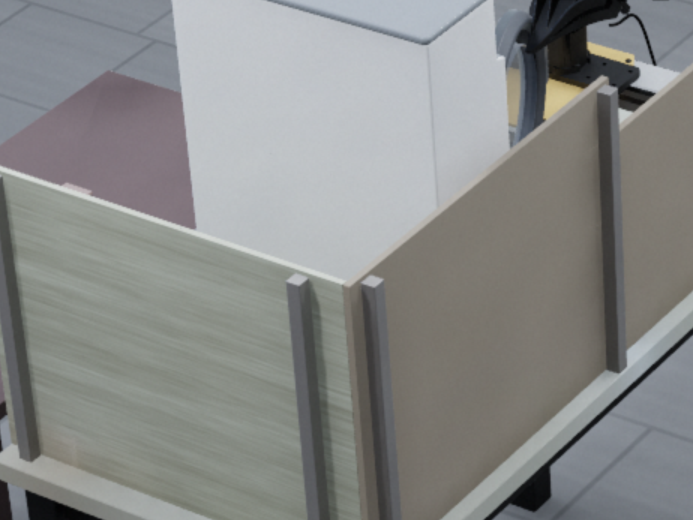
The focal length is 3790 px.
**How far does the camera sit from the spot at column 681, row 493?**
5.82 m, roughly.

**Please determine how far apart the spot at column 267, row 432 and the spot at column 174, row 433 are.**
About 0.15 m.

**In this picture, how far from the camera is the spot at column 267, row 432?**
I'd estimate 4.46 m.

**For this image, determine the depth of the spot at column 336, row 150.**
That's 4.50 m.

